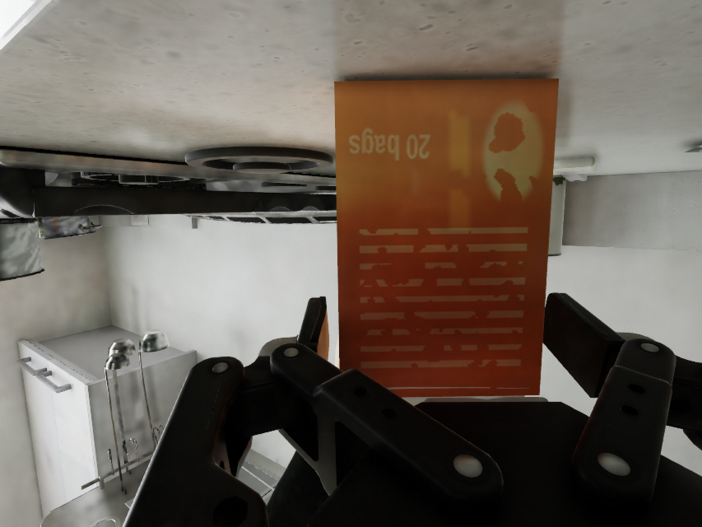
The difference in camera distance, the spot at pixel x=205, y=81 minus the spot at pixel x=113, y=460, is -97.2 centimetres.
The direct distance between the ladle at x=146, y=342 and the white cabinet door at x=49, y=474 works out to 81.5 centimetres.
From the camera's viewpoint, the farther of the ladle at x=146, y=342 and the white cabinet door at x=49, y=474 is the white cabinet door.
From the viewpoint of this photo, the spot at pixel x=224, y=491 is 6.9 centimetres away.
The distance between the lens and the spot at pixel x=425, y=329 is 13.3 centimetres.
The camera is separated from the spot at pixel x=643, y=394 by 8.5 centimetres.
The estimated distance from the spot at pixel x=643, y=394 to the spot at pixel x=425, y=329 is 6.2 centimetres.
